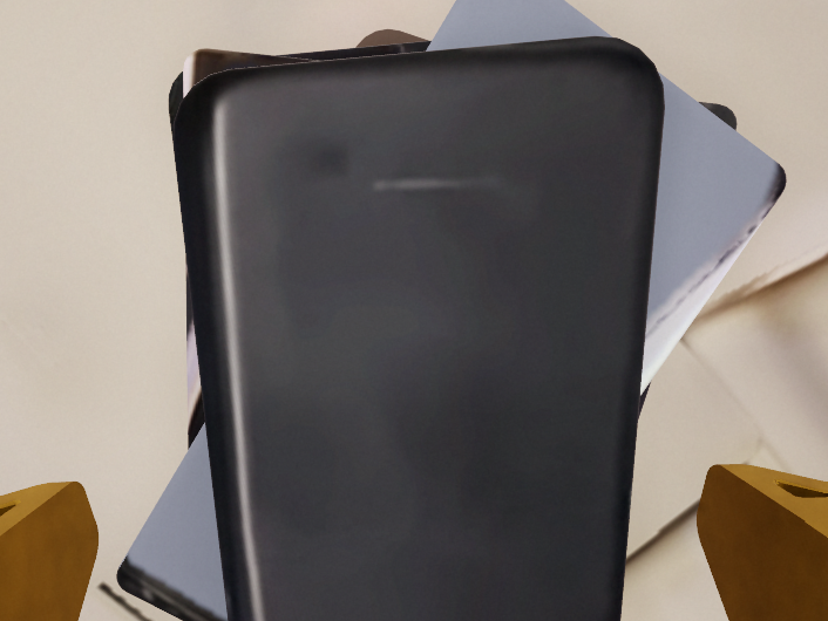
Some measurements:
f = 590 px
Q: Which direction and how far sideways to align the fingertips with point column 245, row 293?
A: 2 cm to the left
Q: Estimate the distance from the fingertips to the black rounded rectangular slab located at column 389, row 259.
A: 4 cm
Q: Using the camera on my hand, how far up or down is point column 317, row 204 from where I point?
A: 4 cm up
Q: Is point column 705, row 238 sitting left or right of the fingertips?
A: Right
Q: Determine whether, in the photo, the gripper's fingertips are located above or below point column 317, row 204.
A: Below
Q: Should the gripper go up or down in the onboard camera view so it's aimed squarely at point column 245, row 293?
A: Up
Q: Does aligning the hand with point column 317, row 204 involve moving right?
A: No
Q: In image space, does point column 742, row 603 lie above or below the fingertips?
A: Below
